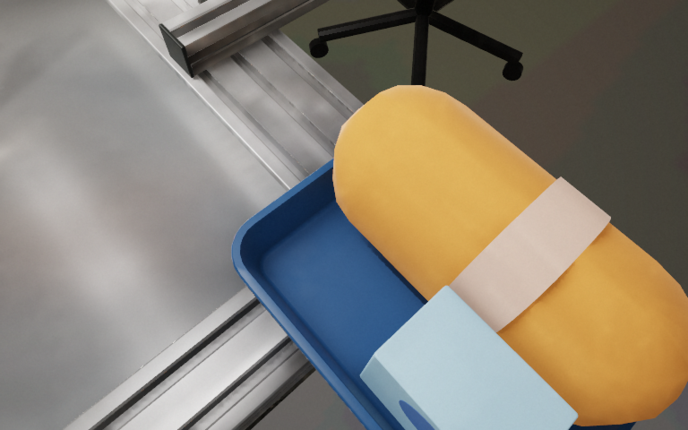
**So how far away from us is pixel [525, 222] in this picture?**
approx. 19.1 cm

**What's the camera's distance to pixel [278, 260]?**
approx. 27.4 cm

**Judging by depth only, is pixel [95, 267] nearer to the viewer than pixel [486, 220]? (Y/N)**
N

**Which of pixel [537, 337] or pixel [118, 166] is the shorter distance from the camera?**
pixel [537, 337]

